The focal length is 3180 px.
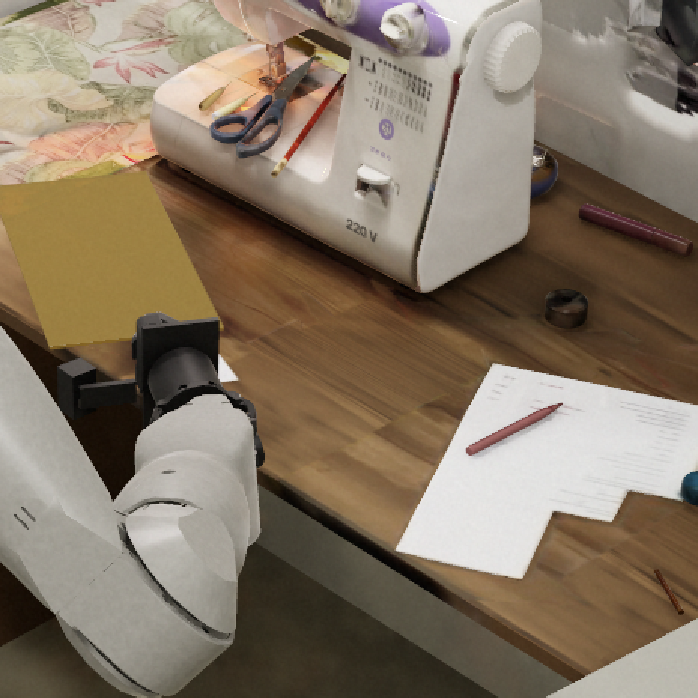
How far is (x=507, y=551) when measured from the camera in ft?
8.560

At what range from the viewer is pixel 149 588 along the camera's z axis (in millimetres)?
2106

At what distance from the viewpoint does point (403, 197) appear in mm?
2873

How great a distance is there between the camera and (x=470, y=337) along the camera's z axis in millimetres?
2878

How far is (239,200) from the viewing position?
3066mm

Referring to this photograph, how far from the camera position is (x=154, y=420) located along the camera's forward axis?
2600mm

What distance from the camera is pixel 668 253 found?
3.011 meters

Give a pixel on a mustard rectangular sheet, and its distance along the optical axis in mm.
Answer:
(119, 262), 2850 mm

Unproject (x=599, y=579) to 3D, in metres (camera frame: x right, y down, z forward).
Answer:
(0.204, 0.188, 2.584)

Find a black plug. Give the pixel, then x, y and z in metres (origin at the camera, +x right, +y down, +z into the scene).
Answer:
[694,20], at (0.320, -0.305, 2.951)

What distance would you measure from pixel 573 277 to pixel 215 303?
0.337 meters

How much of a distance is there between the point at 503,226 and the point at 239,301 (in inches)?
10.08

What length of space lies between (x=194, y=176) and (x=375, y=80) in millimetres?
294

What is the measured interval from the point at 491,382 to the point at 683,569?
302 millimetres

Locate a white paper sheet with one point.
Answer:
[470,506]

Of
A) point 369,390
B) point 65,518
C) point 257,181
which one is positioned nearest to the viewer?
point 65,518

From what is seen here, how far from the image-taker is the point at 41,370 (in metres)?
3.508

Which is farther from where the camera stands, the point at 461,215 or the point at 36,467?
the point at 461,215

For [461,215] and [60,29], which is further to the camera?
[60,29]

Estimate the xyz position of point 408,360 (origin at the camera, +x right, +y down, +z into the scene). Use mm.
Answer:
(53, 10, 2844)
